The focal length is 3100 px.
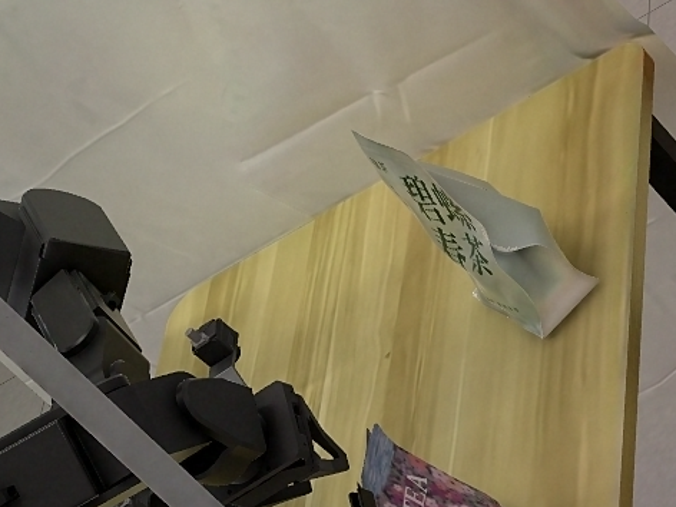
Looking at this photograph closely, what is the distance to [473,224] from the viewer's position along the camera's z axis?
264.3 cm

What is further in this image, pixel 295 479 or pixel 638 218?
pixel 638 218

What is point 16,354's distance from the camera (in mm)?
1757

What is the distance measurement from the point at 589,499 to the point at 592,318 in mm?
229

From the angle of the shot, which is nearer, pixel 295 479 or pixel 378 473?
pixel 295 479

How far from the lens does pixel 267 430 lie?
2.294m

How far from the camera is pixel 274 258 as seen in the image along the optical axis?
3.134 m

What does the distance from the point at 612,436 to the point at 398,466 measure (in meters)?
0.178

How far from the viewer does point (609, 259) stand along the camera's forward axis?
8.877 feet

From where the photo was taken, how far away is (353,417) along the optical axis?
281.6cm

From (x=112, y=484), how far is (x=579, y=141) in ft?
2.772

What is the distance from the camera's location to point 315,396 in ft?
9.475

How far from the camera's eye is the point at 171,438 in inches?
86.36

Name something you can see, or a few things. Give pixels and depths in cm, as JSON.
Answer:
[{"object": "pale green tea pouch", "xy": [517, 269], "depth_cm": 266.7}]

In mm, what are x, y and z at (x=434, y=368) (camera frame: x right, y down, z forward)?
(87, 103, 2778)

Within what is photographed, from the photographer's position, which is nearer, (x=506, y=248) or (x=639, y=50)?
(x=506, y=248)

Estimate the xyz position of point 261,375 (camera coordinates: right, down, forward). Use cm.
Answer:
(-7.4, 11.8, 298.5)

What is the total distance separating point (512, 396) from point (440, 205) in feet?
0.575
